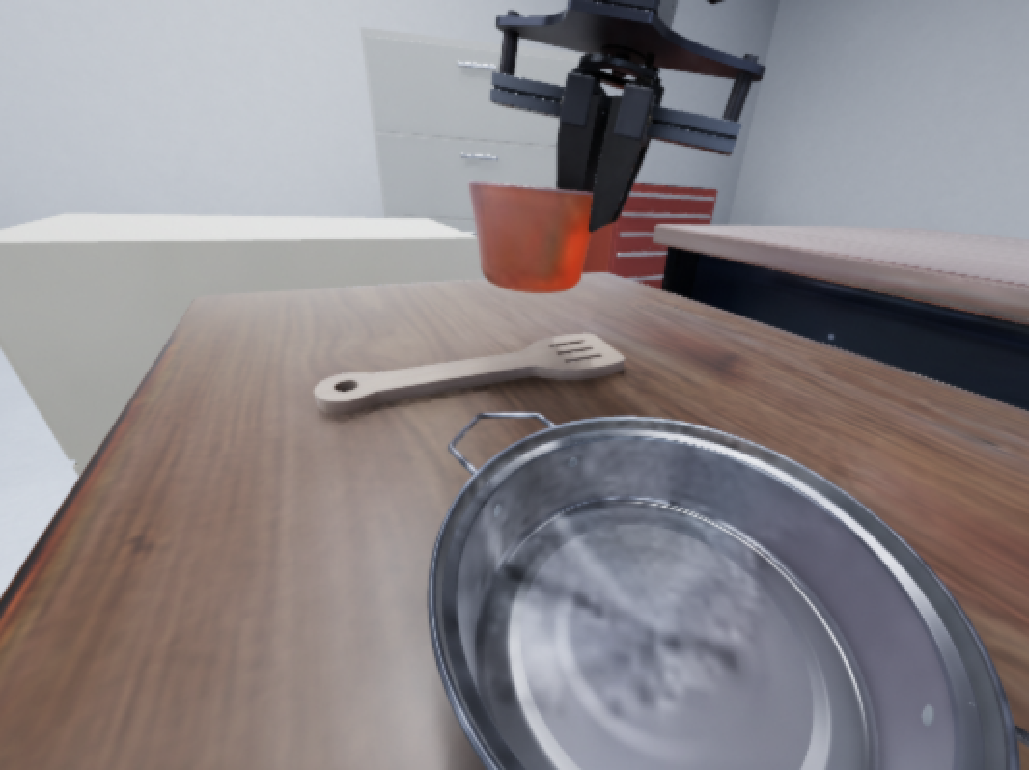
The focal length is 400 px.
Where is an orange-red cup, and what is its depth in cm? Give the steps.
Location: (539, 238)
Edge pixels: (476, 234), (588, 244)
Size in pixels = √((588 - 476)² + (244 - 234)²) = 112 px
Actual size ≈ 4.9 cm
Distance = focal length · actual size / size in pixels = 400 · 4.9 / 112 = 17.5 cm
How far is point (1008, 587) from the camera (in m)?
0.11
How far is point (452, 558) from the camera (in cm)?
8.1
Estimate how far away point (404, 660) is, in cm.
8.7
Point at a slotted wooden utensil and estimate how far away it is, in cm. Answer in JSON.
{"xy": [574, 357], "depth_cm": 22.2}
